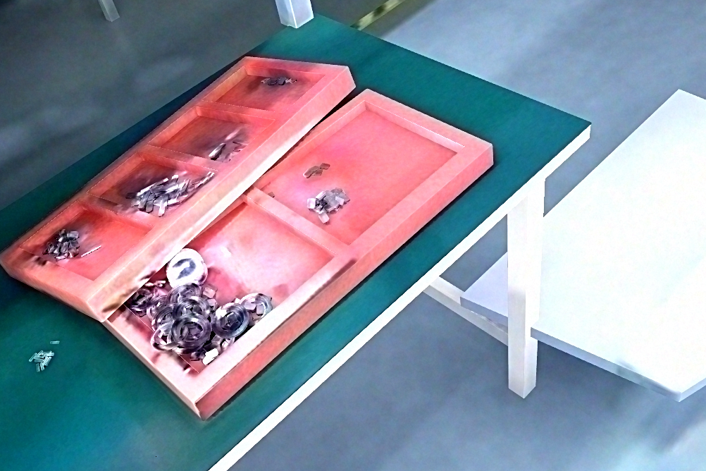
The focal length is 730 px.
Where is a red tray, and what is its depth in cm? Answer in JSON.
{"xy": [112, 283], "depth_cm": 81.0}
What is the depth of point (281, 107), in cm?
102.2
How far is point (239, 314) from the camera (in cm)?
79.7
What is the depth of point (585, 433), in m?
1.416
